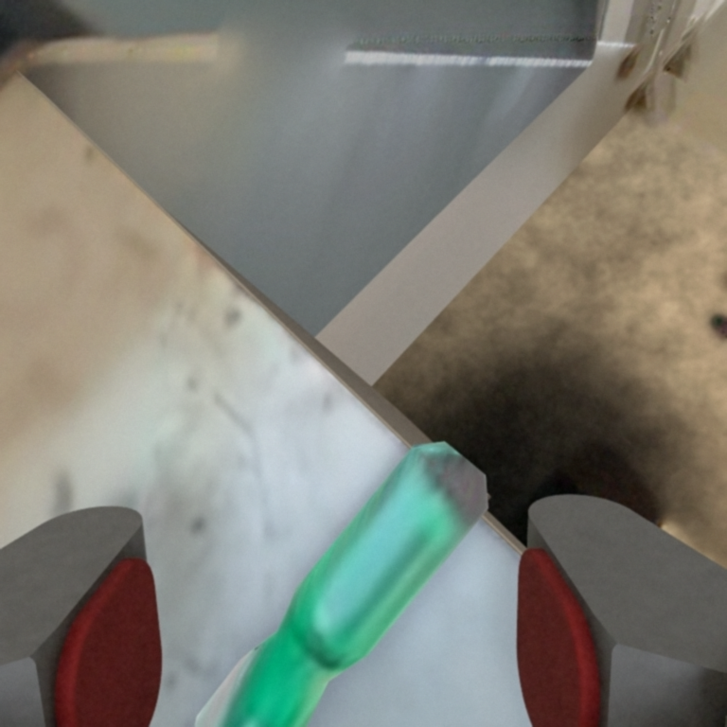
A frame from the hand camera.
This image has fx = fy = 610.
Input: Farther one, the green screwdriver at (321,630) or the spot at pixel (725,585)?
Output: the green screwdriver at (321,630)
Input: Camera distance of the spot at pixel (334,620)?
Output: 130 mm
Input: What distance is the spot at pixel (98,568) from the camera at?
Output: 96 mm
